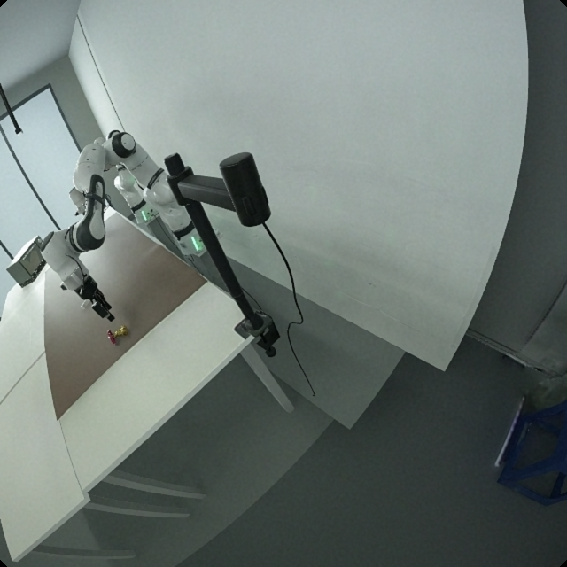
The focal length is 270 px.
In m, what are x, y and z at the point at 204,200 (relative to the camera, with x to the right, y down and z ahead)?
(-0.123, -0.129, 0.399)

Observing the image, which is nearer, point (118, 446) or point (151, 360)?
point (118, 446)

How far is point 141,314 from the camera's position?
0.92 m

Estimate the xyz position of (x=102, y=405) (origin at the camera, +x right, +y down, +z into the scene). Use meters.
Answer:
(-0.580, 0.390, 0.678)

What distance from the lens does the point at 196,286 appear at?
3.133 ft

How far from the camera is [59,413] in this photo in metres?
0.67

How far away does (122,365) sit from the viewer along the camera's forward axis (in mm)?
778

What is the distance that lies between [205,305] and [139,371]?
314 millimetres

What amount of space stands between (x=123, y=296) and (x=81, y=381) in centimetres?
40.8

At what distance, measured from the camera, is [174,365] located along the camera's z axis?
0.73 metres

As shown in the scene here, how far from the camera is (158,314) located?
90.4 cm

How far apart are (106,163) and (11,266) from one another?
5.657ft

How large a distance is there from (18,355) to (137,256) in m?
0.96

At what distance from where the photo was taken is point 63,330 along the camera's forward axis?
38.75 inches

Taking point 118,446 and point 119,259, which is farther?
point 119,259

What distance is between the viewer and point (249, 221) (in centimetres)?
34.2

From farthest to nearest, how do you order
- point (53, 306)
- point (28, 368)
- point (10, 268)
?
point (10, 268)
point (53, 306)
point (28, 368)
